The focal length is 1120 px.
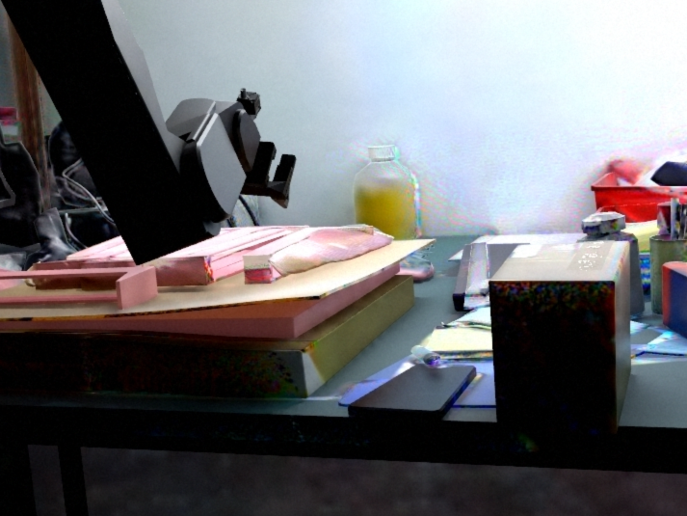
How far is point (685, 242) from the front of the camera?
1.475 metres

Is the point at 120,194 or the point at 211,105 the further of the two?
the point at 211,105

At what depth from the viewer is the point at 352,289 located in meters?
1.475

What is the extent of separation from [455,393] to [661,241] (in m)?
0.472

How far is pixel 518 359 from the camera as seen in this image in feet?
3.445

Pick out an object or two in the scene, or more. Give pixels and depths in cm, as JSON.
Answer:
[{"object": "large tan cardboard sheet", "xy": [280, 288], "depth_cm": 139.6}, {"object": "flat dark grey slab", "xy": [408, 392], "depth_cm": 117.5}, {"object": "flat box", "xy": [112, 367], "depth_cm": 129.2}, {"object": "brown cardboard box", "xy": [565, 309], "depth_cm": 102.9}]

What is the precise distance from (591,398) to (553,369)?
0.043m

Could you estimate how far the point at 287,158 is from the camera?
147.8 centimetres

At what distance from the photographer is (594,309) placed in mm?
1022

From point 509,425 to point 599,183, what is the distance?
1.112 m

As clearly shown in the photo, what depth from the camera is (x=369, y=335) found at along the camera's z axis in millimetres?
1456

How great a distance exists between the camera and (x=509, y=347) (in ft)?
3.447

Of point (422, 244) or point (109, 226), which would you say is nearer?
point (422, 244)

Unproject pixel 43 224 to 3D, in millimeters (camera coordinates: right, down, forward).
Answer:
(-580, -65, 2154)

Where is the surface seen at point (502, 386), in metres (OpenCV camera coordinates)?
(0.150, 0.121, 1.059)

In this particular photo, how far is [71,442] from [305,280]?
0.361 metres

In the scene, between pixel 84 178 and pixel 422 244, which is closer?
pixel 422 244

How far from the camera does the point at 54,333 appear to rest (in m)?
1.330
